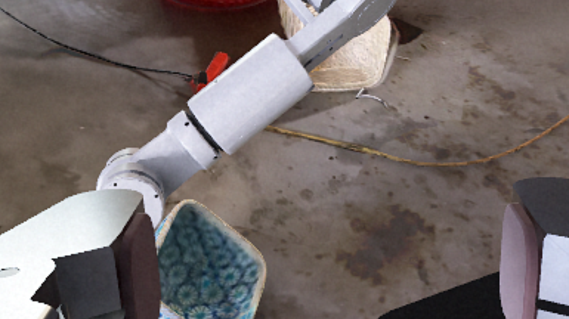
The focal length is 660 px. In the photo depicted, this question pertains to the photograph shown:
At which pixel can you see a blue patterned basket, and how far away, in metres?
[232,279], 1.210 metres

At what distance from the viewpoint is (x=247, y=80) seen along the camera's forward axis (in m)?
0.69

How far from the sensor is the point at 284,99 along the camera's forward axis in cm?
69.8

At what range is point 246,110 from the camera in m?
0.69

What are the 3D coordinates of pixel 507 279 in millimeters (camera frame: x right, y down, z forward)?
(56, 30, 162)

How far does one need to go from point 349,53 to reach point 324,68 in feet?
0.28

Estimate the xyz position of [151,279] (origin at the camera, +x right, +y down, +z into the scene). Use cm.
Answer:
(-3.4, 3.1, 16.7)

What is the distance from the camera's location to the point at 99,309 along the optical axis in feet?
0.47

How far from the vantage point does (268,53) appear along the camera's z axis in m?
0.69

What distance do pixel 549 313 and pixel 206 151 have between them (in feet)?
1.89

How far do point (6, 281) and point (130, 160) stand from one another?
0.60 m

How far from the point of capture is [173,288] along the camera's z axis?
1.18m

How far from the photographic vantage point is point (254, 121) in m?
0.70

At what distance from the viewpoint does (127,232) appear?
0.15 m
